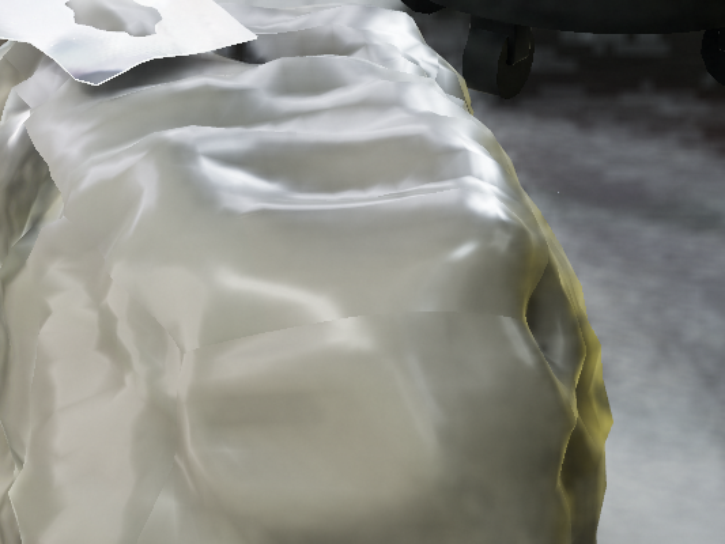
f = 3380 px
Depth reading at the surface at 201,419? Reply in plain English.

Seen from the camera, the surface at 201,419 lies at a depth of 109 centimeters.

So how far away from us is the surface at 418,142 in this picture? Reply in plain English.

From the viewpoint of this photo, the surface at 418,142 is 115 centimeters away.

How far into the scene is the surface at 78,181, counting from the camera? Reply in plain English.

Seen from the camera, the surface at 78,181 lies at a depth of 114 centimeters.

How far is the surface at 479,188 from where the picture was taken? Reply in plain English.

The camera sees the surface at 479,188 at a depth of 112 centimeters.

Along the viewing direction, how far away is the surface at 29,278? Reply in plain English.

From the viewpoint of this photo, the surface at 29,278 is 114 centimeters away.

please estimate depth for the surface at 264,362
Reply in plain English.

Along the camera's viewing axis, the surface at 264,362 is 107 centimeters out.

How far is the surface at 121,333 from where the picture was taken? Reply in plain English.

From the viewpoint of this photo, the surface at 121,333 is 109 centimeters away.

